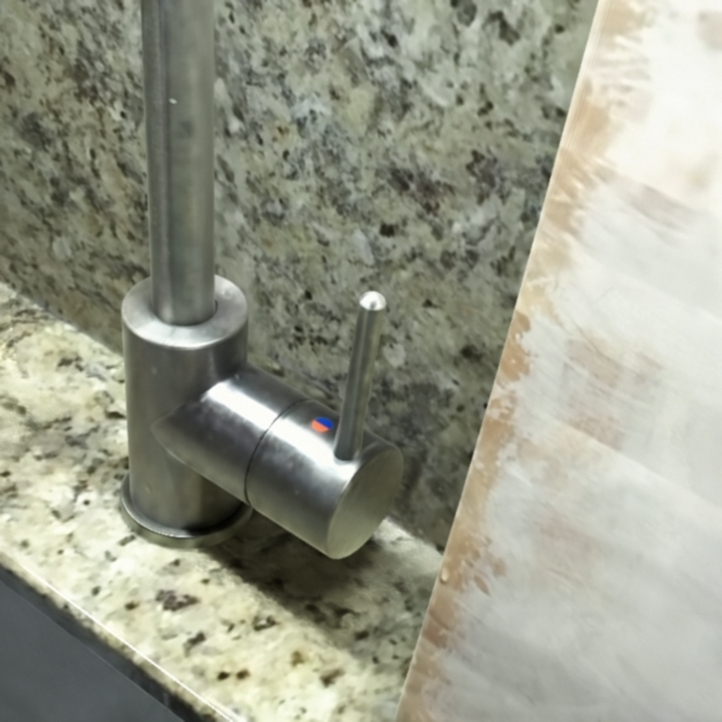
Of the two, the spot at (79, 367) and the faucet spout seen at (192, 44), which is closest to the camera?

faucet spout seen at (192, 44)

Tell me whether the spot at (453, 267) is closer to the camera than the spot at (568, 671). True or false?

false

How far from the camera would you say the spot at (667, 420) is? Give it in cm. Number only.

38.2

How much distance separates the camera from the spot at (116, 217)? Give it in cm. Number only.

61.7

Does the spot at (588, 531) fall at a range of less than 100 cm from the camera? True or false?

true

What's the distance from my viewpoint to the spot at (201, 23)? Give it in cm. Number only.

44.9

